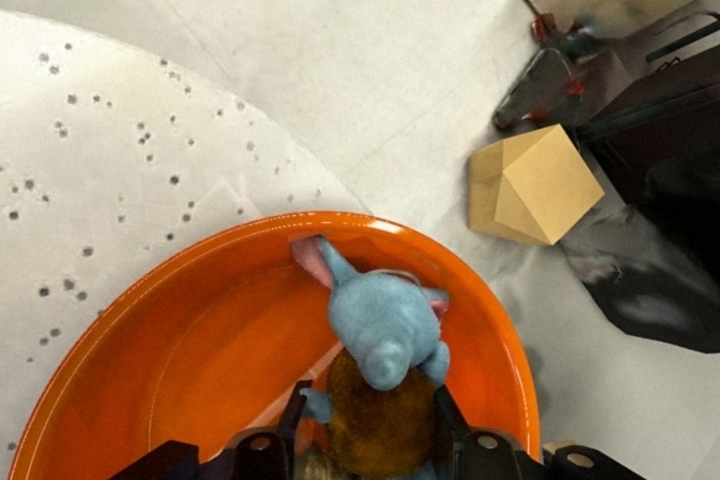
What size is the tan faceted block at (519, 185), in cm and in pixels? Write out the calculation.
Real size ≈ 23.5 cm
Edge pixels: (493, 144), (556, 241)
Size in the image = √((556 - 493)² + (241 - 144)²) = 116 px
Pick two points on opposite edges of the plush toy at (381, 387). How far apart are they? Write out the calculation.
Real size ≈ 4.9 cm
Edge pixels: (299, 393), (443, 384)
Size in the image = √((443 - 299)² + (393 - 384)²) = 144 px
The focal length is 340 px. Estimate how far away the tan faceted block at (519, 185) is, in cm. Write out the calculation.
Depth = focal length · real size / size in the image = 340 · 23.5 / 116 = 68.9 cm
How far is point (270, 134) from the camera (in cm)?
15.2
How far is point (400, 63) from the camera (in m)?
0.803
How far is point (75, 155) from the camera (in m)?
0.132
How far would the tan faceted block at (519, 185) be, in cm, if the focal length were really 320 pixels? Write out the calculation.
Depth = focal length · real size / size in the image = 320 · 23.5 / 116 = 64.8 cm
